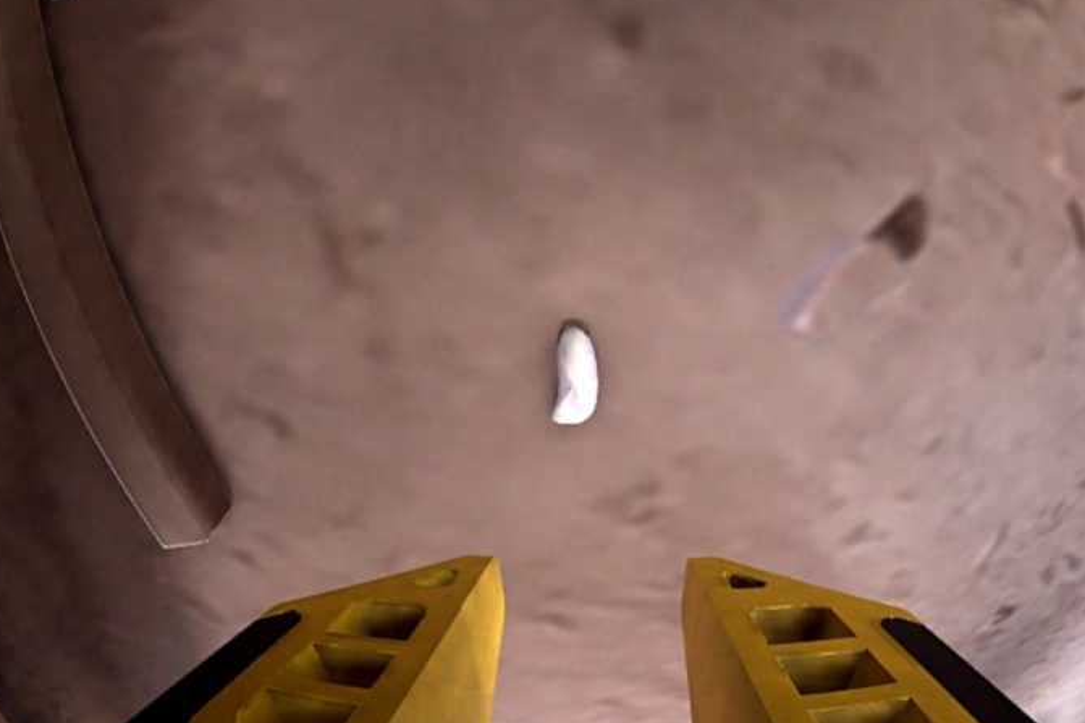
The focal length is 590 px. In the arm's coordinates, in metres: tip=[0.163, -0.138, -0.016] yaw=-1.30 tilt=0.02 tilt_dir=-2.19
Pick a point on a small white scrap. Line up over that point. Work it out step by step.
Small white scrap: pixel (578, 361)
Going straight down, the gripper lands at: (594, 408)
Error right in the picture: about -0.004 m
Error up in the picture: about 0.016 m
Picture right, in the arm's axes = (cos(yaw), sin(yaw)) = (cos(-1.30), sin(-1.30)) = (0.267, -0.964)
Picture up, in the arm's axes = (-sin(yaw), cos(yaw)) = (0.964, 0.267)
Move = error right * picture right + error up * picture up = -0.004 * (0.267, -0.964) + 0.016 * (0.964, 0.267) = (0.014, 0.008) m
Goal = tip + move = (0.163, -0.138) + (0.014, 0.008) = (0.177, -0.130) m
Distance to move = sqrt(0.014^2 + 0.008^2) = 0.016 m
Lined up already (within 0.02 m)? 0.016 < 0.02, so yes
